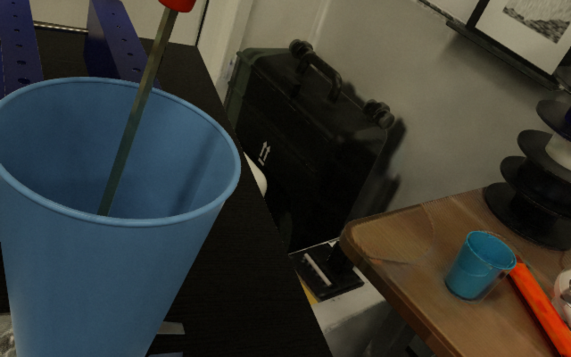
Who's closer to the camera, pixel (442, 231) or the small cyan cup located at (463, 281)?
=> The small cyan cup located at (463, 281) is in front.
From the camera's viewpoint, is pixel (437, 223) closer in than pixel (484, 342)?
=> No.
At what distance from the camera does pixel (20, 133) appear? Give it in centimetres.
=> Close to 21.7 cm.
Pixel (501, 34) or pixel (328, 97), farther from camera?
=> Looks like pixel (328, 97).
Does the gap between the lens and pixel (504, 137) exceed 290 cm?
=> No.
Could you work out the distance between pixel (437, 223) and the small cyan cup located at (463, 281)? Give it in centimetres.
=> Roughly 18.3 cm in a straight line.
Give me the direct distance from pixel (501, 34) to pixel (484, 342). Give it in centimetres.
=> About 78.3 cm, straight-line.
